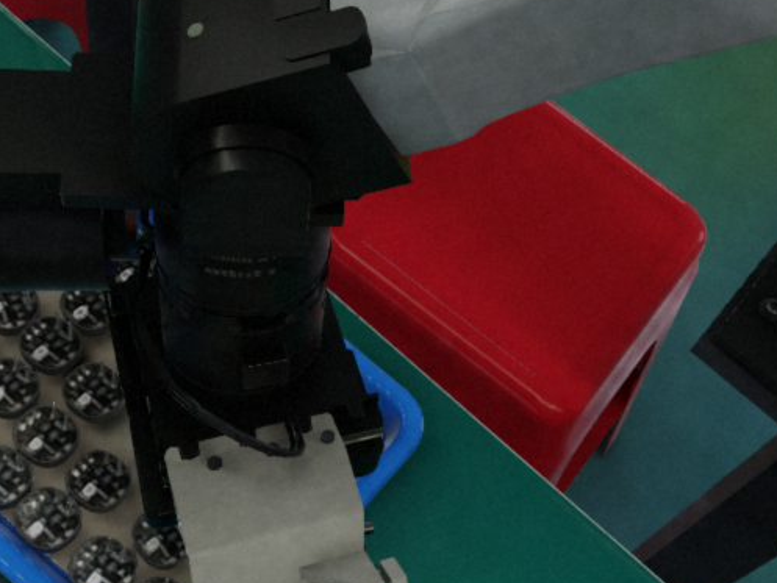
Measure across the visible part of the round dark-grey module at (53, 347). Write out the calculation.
Actual size ~ 2.9 cm
Edge pixels: (29, 323), (73, 367)
Size in pixels = sqrt((73 - 29)**2 + (367 - 323)**2) = 62 px
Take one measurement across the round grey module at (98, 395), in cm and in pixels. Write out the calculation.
Actual size ~ 2.9 cm
Edge pixels: (72, 370), (116, 413)
Size in pixels = sqrt((116 - 72)**2 + (413 - 370)**2) = 62 px
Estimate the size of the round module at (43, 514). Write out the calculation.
Actual size ~ 2.9 cm
Edge pixels: (25, 496), (71, 542)
Size in pixels = sqrt((71 - 25)**2 + (542 - 496)**2) = 65 px
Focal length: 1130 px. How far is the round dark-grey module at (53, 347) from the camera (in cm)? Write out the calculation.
Distance from the camera = focal length * actual size / size in pixels = 1130 * 2.9 / 62 = 52.9 cm
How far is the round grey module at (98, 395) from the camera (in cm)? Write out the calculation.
Distance from the camera = focal length * actual size / size in pixels = 1130 * 2.9 / 62 = 52.9 cm
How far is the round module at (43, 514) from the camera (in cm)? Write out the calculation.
Distance from the camera = focal length * actual size / size in pixels = 1130 * 2.9 / 65 = 50.4 cm
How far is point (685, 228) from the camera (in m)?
0.988
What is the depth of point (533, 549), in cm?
56.4
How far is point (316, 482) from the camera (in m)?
0.391
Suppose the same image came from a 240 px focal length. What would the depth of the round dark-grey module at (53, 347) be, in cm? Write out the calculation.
Distance from the camera = focal length * actual size / size in pixels = 240 * 2.9 / 62 = 11.2 cm
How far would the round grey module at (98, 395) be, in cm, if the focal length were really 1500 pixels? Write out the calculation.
Distance from the camera = focal length * actual size / size in pixels = 1500 * 2.9 / 62 = 70.2 cm
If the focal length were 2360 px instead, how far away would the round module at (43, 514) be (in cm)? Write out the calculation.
Distance from the camera = focal length * actual size / size in pixels = 2360 * 2.9 / 65 = 105.3 cm
